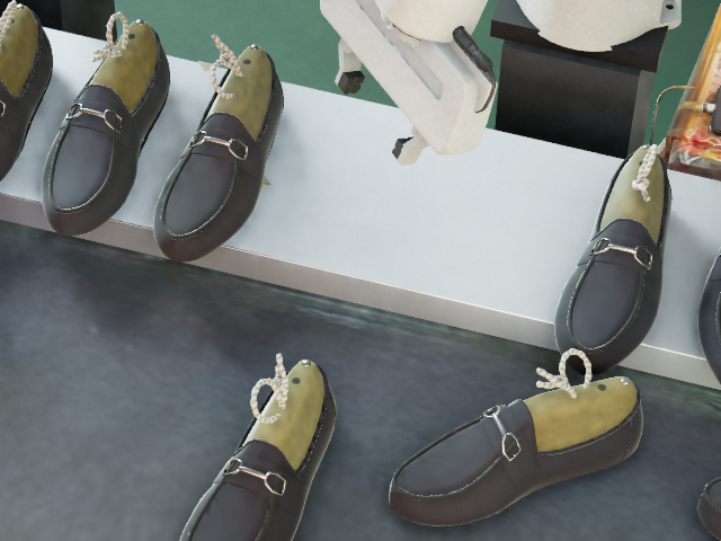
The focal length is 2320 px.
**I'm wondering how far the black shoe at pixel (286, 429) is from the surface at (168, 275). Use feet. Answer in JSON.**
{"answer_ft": 0.9}

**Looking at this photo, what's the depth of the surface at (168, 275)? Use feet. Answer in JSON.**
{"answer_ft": 7.1}

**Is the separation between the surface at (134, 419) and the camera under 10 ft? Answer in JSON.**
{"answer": true}

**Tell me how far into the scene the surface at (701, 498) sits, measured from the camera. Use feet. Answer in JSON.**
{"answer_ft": 6.4}

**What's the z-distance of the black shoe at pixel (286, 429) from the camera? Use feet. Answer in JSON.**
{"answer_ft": 6.4}

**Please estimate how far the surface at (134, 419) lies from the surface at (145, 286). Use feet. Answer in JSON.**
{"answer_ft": 0.5}

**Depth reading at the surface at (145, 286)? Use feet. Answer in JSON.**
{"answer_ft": 7.0}

